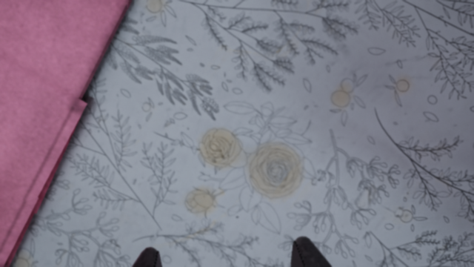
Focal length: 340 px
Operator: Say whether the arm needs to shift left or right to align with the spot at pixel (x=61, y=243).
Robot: Left.
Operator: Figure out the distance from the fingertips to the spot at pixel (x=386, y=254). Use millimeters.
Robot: Roughly 182 millimeters.
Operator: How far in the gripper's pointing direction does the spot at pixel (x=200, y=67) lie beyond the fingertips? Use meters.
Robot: Roughly 0.15 meters.
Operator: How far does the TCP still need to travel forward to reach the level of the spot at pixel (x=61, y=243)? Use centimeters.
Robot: Roughly 10 centimeters.
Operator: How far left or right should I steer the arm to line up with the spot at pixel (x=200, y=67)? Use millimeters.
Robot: 12 millimeters to the left.
